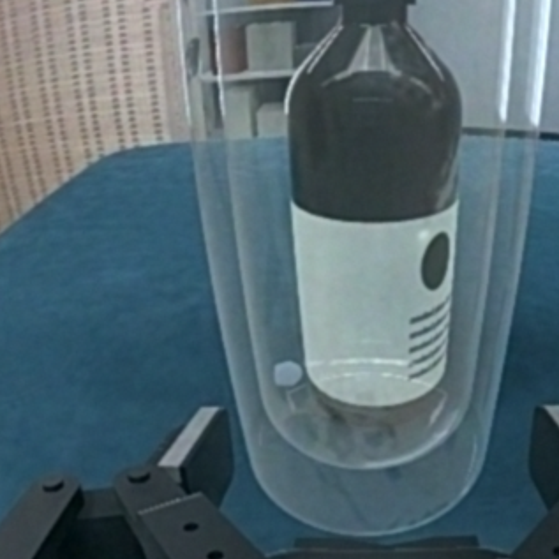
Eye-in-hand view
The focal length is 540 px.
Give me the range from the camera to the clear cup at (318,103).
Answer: 7.1cm
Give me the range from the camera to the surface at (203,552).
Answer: 7.1cm
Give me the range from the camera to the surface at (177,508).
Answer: 8.3cm
